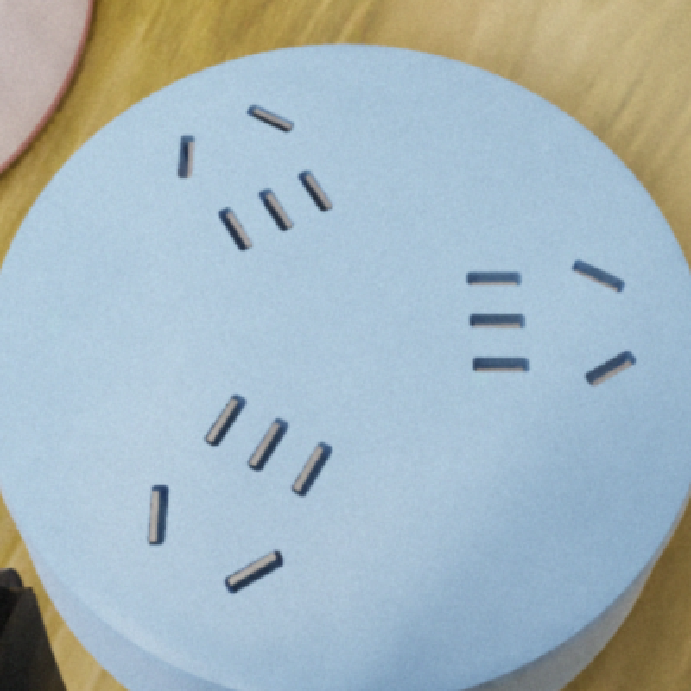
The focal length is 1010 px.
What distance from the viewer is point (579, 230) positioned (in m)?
0.140

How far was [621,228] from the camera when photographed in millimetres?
141

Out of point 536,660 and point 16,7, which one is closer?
point 536,660

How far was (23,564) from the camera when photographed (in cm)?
20.3

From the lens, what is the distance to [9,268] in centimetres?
13.7

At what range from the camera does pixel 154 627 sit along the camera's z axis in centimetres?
11.7

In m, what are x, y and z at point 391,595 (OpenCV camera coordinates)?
(0.005, 0.029, 0.119)

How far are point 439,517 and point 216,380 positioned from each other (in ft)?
0.108

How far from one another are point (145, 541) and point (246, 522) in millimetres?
12

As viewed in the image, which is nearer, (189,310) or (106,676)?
(189,310)

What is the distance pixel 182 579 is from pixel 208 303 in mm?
36

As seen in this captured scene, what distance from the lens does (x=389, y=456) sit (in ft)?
0.414

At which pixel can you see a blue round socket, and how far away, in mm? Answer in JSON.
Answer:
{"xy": [235, 316], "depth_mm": 134}

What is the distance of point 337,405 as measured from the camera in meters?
0.129

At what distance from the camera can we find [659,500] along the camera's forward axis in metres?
0.124

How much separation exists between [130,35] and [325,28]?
44mm

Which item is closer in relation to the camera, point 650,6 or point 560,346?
point 560,346

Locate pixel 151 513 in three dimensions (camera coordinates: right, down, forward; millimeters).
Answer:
(-24, 20, 124)
